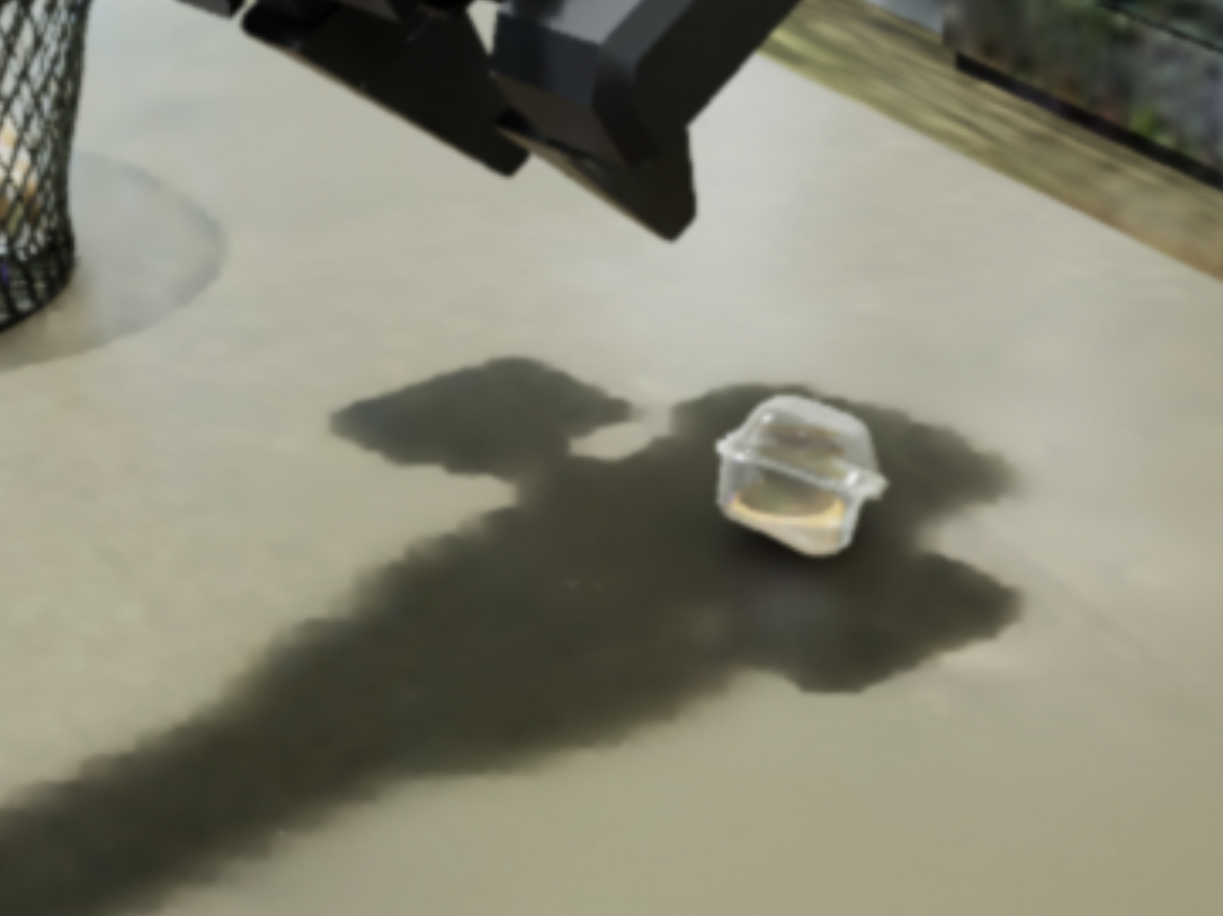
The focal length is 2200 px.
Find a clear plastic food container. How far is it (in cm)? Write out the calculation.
Position in the image: (792, 498)
Edges: (726, 438), (862, 499)
Size in pixels = √((862 - 726)² + (499 - 438)²) = 149 px
Physical size ≈ 3.9 cm
Depth = focal length × physical size / size in pixels = 2200 × 3.9 / 149 = 57.6 cm
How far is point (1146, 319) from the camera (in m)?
0.723
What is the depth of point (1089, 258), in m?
0.769
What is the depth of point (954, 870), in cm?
46.0
